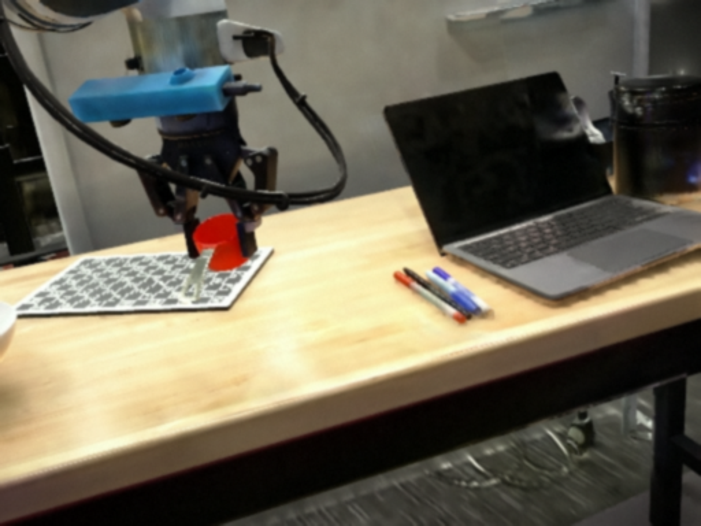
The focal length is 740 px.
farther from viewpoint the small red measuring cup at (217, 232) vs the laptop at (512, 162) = laptop
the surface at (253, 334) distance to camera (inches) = 31.3
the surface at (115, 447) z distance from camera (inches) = 24.3
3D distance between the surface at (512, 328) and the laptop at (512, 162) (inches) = 14.2
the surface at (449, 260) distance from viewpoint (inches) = 36.7
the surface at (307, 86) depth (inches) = 52.8
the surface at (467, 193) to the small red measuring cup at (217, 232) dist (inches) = 15.0
